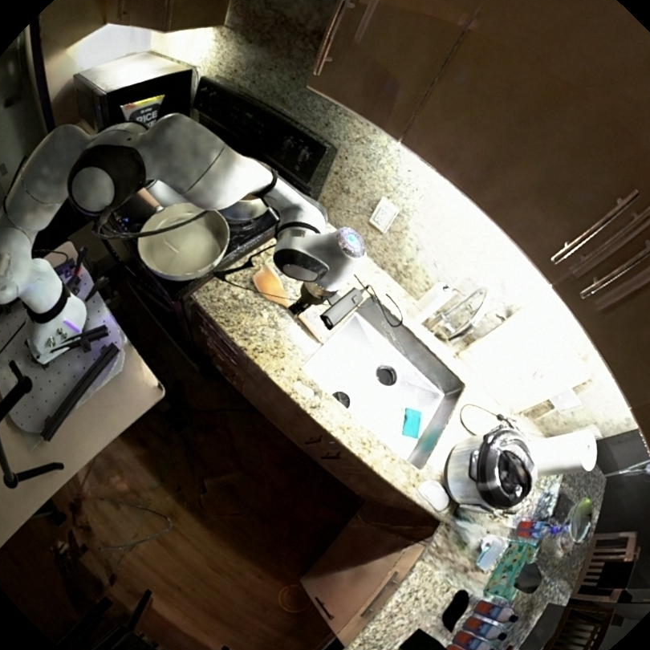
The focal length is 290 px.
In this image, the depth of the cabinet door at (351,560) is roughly 0.995 m.
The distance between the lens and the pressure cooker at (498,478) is 0.614 m.
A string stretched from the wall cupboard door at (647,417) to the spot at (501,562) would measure 0.765 m.
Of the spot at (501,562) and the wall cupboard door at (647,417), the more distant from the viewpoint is the spot at (501,562).
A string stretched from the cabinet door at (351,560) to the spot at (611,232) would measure 1.416 m.
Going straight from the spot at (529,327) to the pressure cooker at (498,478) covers 0.490 m.
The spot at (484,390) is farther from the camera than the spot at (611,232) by 0.721 m.
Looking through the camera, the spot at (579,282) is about 0.396 m away.
